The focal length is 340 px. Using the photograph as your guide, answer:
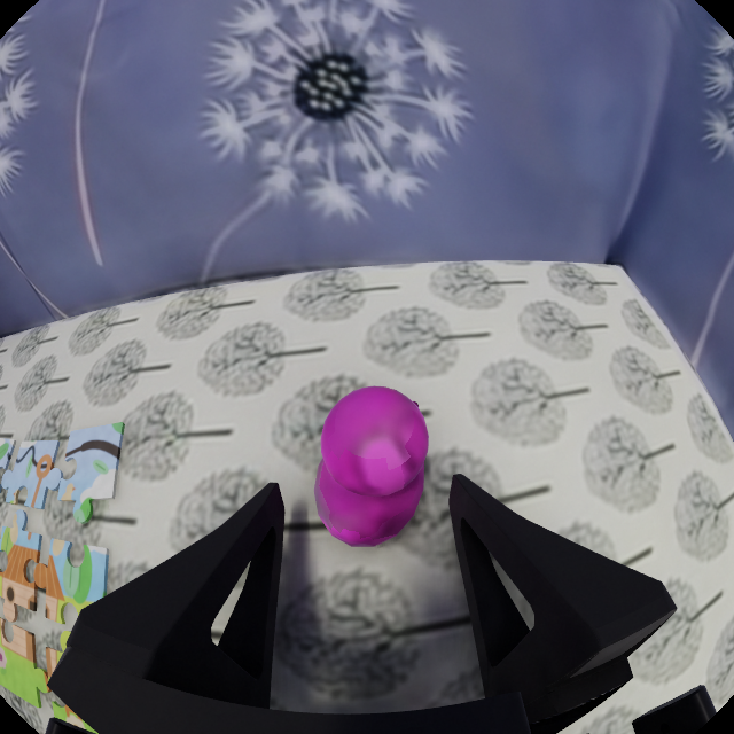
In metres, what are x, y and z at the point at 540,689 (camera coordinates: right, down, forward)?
(0.034, 0.063, 0.038)

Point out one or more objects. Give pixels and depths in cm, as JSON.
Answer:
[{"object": "magenta toy", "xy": [380, 489], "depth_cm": 9.8}]

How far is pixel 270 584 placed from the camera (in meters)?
0.082

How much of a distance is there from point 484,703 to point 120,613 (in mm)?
56

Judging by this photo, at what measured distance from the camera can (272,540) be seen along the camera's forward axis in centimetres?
9.2

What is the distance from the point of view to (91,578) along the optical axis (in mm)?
92

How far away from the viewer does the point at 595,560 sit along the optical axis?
0.153 feet

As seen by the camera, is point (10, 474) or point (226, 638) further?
point (10, 474)

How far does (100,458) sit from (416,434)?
153 millimetres

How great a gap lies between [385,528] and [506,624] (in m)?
0.049

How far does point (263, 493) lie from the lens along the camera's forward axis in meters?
0.093

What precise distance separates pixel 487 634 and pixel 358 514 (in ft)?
0.180

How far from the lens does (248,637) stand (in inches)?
2.75

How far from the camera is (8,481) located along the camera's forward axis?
0.113 meters

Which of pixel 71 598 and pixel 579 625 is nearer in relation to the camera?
pixel 579 625

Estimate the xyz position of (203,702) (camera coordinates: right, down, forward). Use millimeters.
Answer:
(-21, 43, 24)

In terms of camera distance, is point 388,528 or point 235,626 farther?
point 388,528

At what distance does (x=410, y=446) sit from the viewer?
0.098 metres
